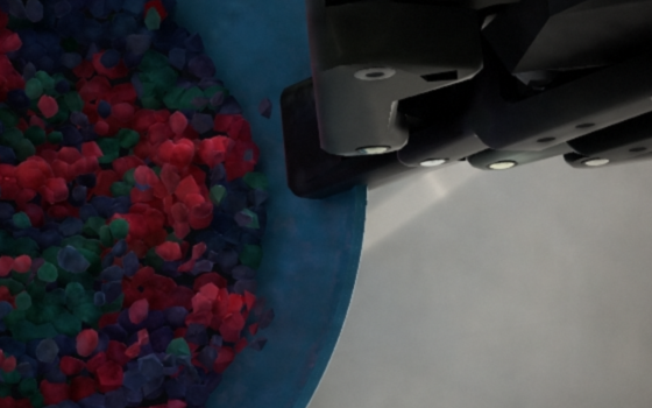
Estimate how far point (225, 7) lies from point (500, 368) in the physical scene. (Unit: mm) Just the number.
118

I'm trying to tell which is farther from the camera, point (18, 149) or point (500, 368).
point (500, 368)

I need the actual distance from point (45, 15) to point (18, 149), not the on-screen one. (Unit: mm) Just the number.
30

i need the depth for point (600, 234)
(Unit: mm) Just the number.
403

